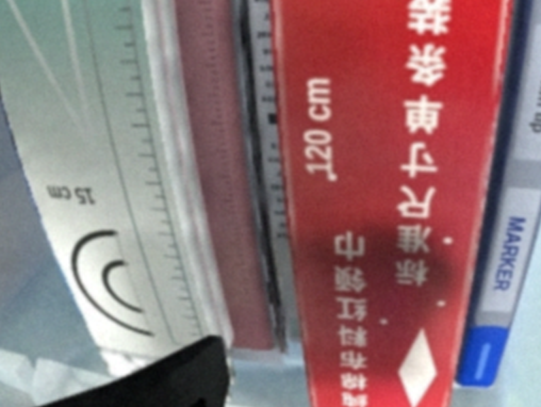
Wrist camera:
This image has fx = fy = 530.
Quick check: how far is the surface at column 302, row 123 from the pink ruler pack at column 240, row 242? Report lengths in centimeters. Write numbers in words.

Seven centimetres.

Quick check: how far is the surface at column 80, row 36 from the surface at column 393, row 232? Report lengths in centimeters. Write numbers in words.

Eleven centimetres.

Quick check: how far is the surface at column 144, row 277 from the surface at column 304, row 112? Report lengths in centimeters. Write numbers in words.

Nine centimetres.

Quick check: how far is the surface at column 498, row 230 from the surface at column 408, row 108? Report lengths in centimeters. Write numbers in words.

Six centimetres.

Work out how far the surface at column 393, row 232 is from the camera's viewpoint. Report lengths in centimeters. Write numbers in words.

Sixteen centimetres.

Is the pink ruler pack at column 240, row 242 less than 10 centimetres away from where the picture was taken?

No.

